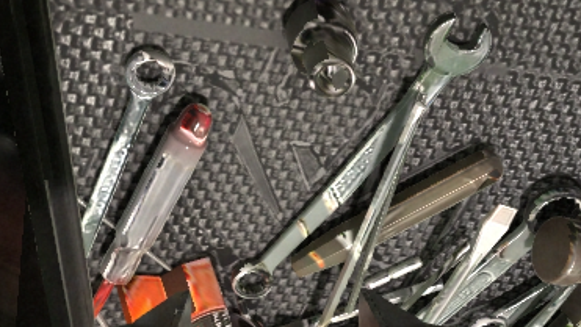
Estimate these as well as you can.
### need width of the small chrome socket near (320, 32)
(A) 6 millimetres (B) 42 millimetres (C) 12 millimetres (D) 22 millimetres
(D)

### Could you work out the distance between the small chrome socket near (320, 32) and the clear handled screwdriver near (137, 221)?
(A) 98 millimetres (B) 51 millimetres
(A)

